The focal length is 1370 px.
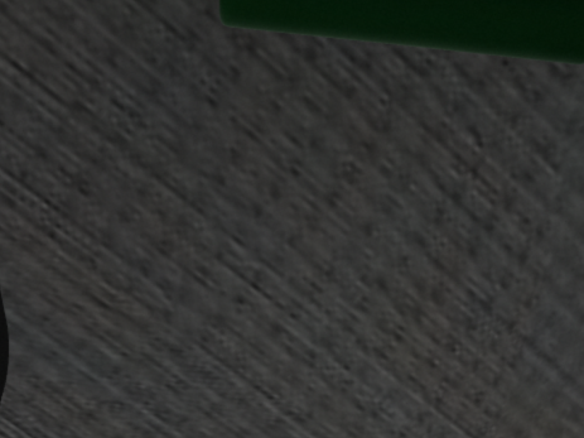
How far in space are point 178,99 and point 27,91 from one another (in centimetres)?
3.5

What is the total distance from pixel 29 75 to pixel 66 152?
2.3 centimetres

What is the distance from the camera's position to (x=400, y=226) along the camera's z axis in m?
0.342

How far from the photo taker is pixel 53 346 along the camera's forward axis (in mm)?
374

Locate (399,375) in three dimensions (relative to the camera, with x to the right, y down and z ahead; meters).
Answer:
(0.029, 0.043, 0.375)

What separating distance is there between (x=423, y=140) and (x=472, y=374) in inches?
3.13

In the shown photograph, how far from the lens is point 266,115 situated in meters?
0.323

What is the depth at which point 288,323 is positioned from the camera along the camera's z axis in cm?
36.5

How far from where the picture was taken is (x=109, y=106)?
0.324 meters

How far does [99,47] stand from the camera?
0.314 m

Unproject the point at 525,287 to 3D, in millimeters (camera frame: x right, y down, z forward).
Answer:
(60, 18, 353)

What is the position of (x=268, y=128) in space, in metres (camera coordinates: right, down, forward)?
(-0.006, -0.022, 0.325)

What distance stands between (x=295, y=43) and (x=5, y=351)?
0.172 m

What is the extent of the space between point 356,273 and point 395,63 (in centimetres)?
6.4

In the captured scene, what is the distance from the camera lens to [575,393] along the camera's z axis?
0.376m

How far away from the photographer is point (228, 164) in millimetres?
333

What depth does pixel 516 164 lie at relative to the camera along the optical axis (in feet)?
1.078

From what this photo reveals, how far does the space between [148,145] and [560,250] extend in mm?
107
